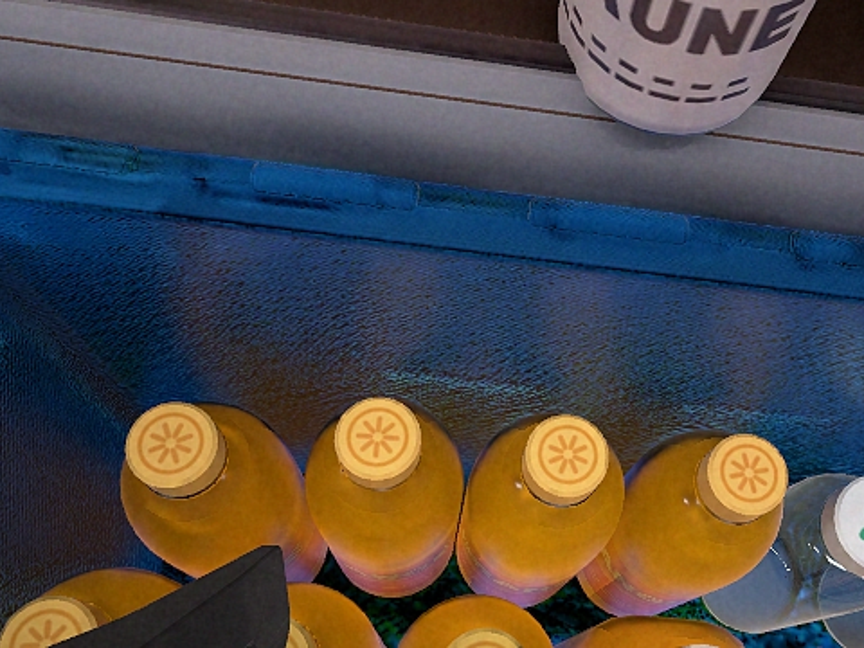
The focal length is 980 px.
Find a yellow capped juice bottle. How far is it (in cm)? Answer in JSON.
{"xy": [371, 467], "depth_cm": 33.9}
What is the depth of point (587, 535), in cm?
37.5
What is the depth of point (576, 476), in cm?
34.5
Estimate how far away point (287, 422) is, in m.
0.458
